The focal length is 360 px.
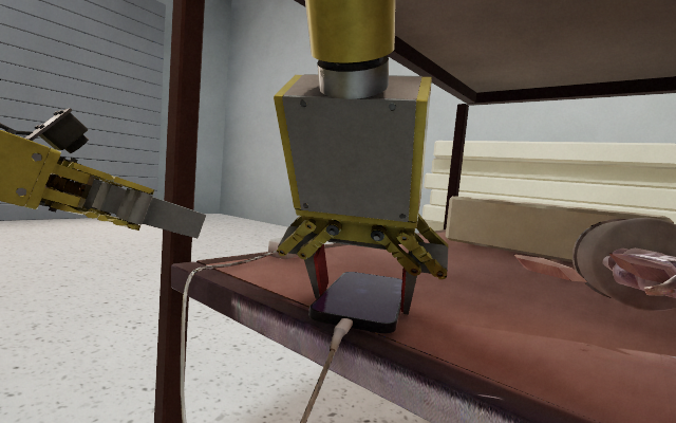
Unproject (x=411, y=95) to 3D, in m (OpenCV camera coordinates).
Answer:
(0.041, -0.065, 0.205)

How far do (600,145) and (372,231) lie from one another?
198.9cm

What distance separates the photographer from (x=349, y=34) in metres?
0.18

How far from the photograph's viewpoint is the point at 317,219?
0.936 feet

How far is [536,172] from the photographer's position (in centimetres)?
200.3

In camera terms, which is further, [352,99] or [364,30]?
[352,99]

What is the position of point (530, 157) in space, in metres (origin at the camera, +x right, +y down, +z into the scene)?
(1.034, -0.292, 1.949)

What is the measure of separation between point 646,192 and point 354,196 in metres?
2.06

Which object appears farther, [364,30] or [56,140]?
[56,140]

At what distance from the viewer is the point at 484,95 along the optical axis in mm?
1050

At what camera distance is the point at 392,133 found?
215mm

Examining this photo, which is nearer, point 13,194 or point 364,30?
point 364,30

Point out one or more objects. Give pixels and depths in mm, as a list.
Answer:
- white cable plug [340,329]: 272 mm
- black smartphone [371,294]: 357 mm

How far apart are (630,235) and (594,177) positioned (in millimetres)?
1854

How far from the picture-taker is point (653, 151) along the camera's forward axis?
166.5cm

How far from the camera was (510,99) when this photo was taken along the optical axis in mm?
1005

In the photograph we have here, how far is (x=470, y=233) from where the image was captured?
0.81 meters

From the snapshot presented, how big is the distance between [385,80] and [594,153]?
2.02 m
